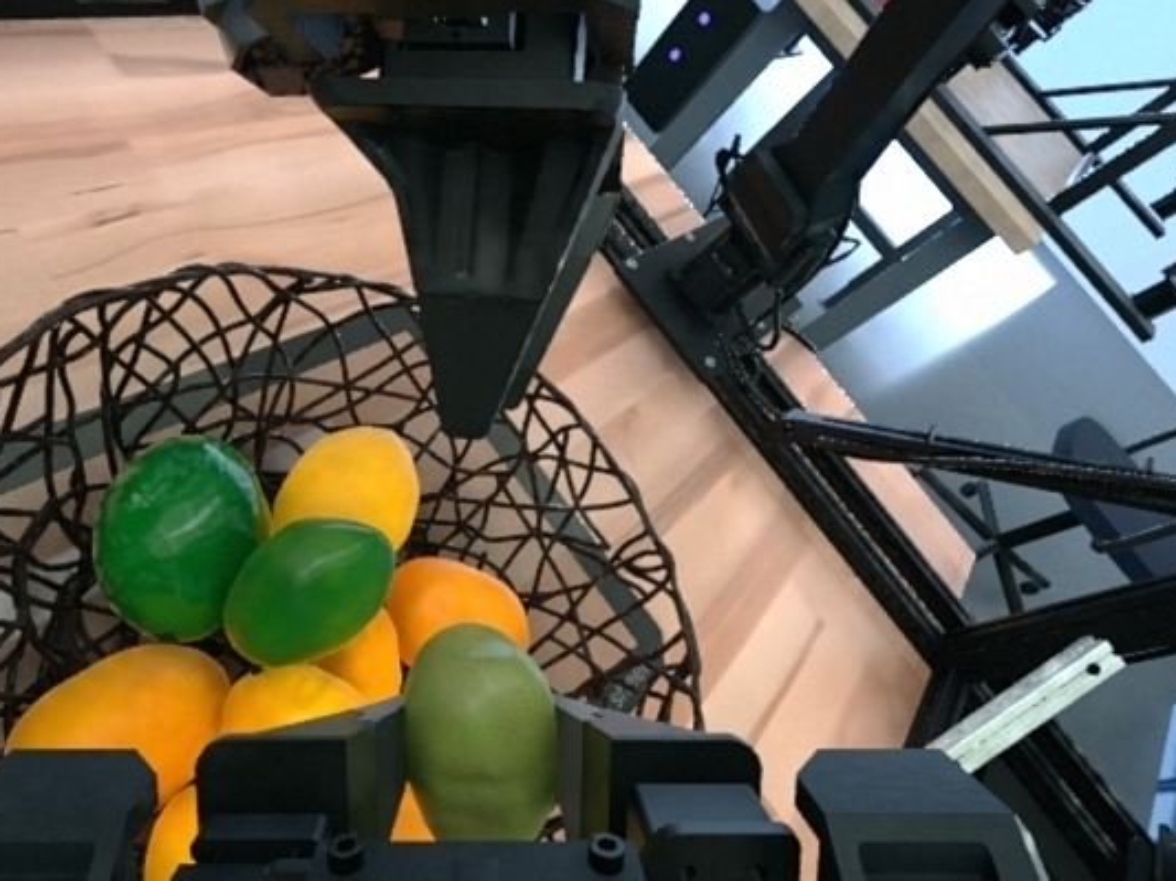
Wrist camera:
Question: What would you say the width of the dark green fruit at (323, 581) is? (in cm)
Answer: 7 cm

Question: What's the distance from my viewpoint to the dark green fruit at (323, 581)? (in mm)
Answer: 261 mm

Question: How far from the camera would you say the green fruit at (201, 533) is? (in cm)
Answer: 28 cm

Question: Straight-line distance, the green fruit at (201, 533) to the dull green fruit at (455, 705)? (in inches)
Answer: 6 in

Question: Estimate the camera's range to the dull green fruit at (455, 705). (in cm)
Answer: 18 cm

